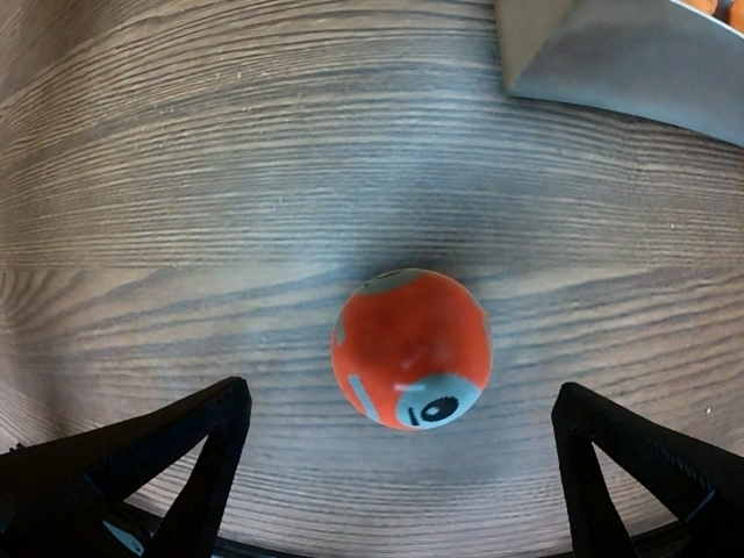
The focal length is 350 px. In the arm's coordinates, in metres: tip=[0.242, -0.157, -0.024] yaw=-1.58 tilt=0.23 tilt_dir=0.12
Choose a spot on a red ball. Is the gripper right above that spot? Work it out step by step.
Red ball: pixel (406, 359)
Spot straight below the gripper: (403, 396)
Gap right in the picture ~ 0.001 m
Gap up in the picture ~ 0.011 m
Picture right, in the arm's axes = (cos(yaw), sin(yaw)) = (cos(-1.58), sin(-1.58)) = (-0.009, -1.000)
Picture up, in the arm's axes = (-sin(yaw), cos(yaw)) = (1.000, -0.009)
Move = gap right * picture right + gap up * picture up = 0.001 * (-0.009, -1.000) + 0.011 * (1.000, -0.009) = (0.011, -0.001) m
Goal = tip + move = (0.242, -0.157) + (0.011, -0.001) = (0.253, -0.158) m
Distance to move = sqrt(0.011**2 + (-0.001)**2) = 0.011 m
Lined up (within 0.02 m)? 0.011 < 0.02, so yes
